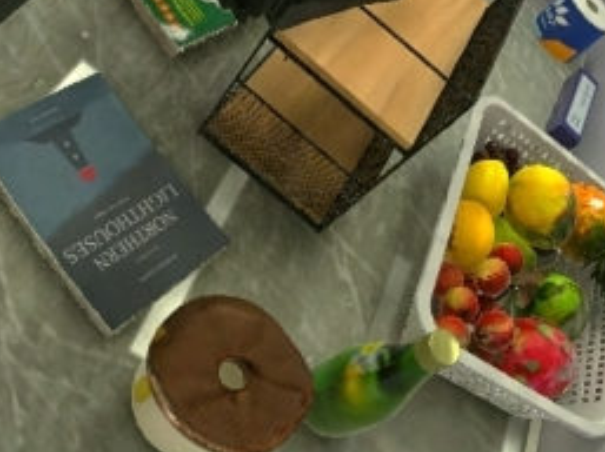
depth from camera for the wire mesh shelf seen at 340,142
74.3cm
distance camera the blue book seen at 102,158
59.1cm
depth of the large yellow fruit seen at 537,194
68.9cm
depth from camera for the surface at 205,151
67.2cm
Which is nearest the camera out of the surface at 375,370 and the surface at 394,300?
the surface at 375,370
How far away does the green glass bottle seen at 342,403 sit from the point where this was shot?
52.6cm
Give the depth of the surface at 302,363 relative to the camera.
49.9cm
